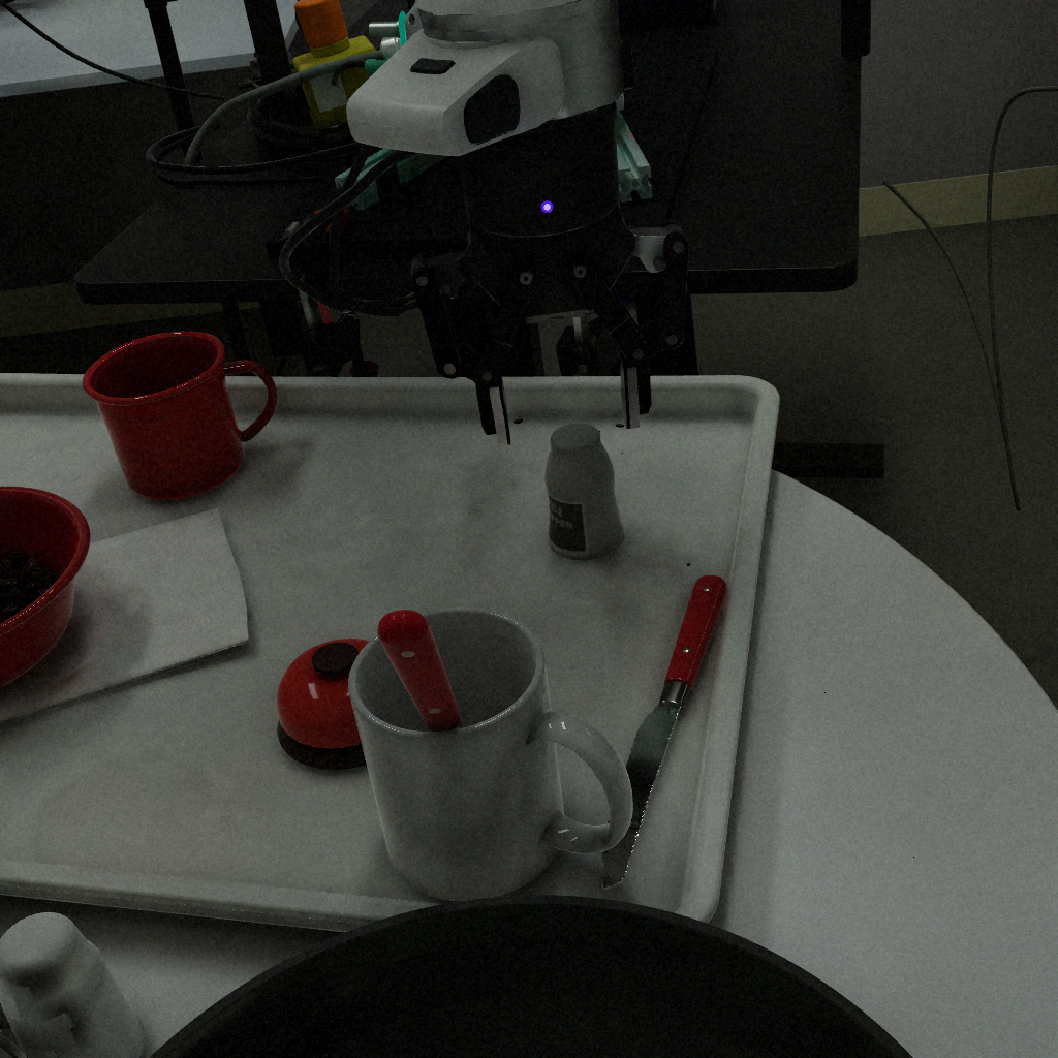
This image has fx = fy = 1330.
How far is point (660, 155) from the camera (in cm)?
108.5
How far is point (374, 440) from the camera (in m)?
0.896
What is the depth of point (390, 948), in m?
0.496
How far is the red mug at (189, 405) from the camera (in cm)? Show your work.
Real span ≈ 10.9 cm
Opposite edges: (111, 442), (266, 371)
Span in pixels = √((266 - 111)² + (442 - 371)²) = 170 px
Distance = focal length × real span / span in pixels = 1330 × 10.9 / 170 = 85.3 cm
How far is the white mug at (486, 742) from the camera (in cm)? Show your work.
Real span ≈ 8.7 cm
Opposite edges: (374, 792), (562, 710)
Span in pixels = √((562 - 374)² + (792 - 710)²) = 205 px
Distance = focal length × real span / span in pixels = 1330 × 8.7 / 205 = 56.4 cm
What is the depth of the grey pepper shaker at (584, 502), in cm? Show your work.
Real span ≈ 7.8 cm
Opposite edges: (580, 422), (587, 559)
Span in pixels = √((587 - 580)² + (559 - 422)²) = 137 px
Distance = focal length × real span / span in pixels = 1330 × 7.8 / 137 = 75.7 cm
